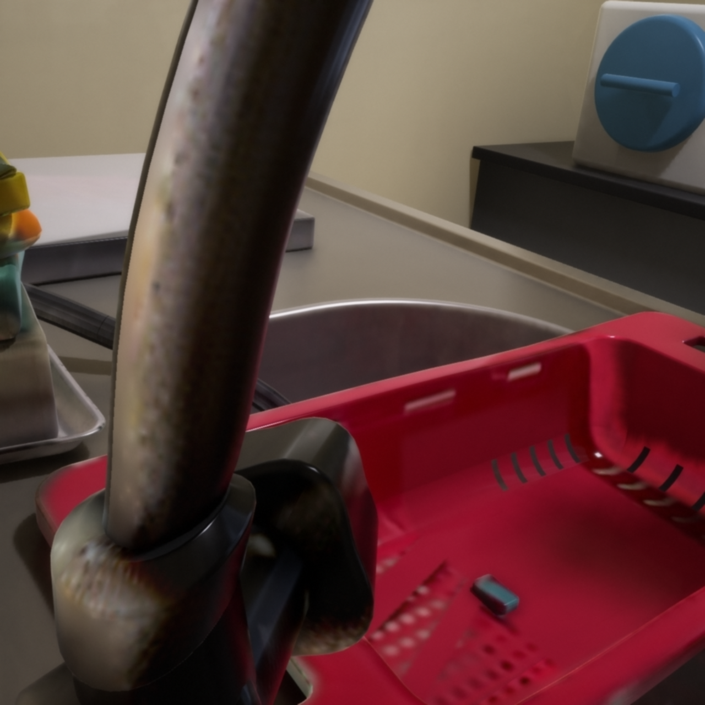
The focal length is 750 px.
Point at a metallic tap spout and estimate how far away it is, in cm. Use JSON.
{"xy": [266, 116], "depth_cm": 7.8}
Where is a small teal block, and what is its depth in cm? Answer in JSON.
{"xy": [494, 598], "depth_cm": 35.7}
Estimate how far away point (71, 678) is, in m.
0.103
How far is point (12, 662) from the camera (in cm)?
24.3
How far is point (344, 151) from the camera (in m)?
1.696
